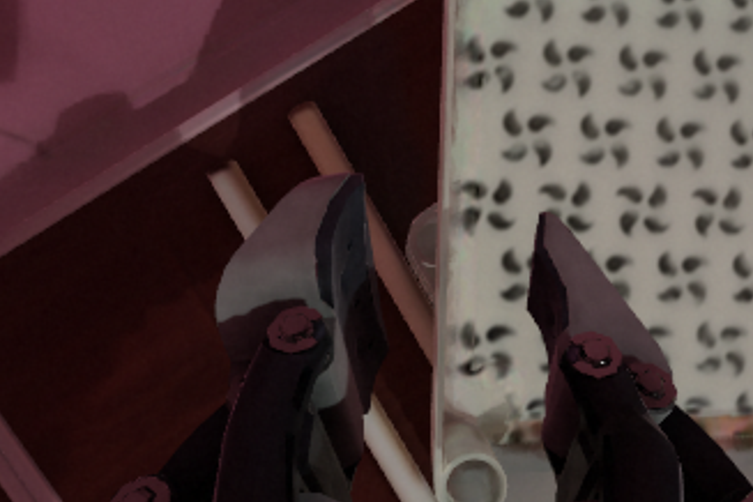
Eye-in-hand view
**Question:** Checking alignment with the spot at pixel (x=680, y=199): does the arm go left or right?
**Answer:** Right.

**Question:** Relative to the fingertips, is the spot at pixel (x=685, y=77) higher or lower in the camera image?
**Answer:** Higher.

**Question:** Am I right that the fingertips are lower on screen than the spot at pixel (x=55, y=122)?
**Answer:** Yes.

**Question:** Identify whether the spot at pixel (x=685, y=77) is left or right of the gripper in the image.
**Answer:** Right.

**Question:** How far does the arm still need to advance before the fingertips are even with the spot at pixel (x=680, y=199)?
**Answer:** 37 millimetres.

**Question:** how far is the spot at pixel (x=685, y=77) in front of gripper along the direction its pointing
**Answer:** 69 millimetres.

